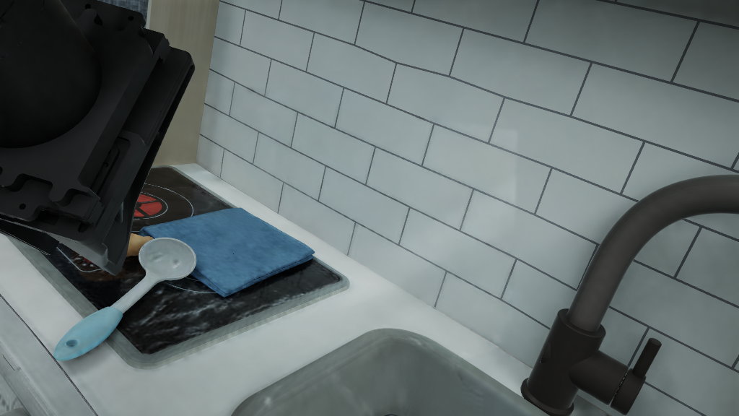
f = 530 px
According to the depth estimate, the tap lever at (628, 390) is 32.4 cm from the camera.
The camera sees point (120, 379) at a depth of 29.0 cm.
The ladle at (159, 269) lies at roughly 38.7 cm from the camera.
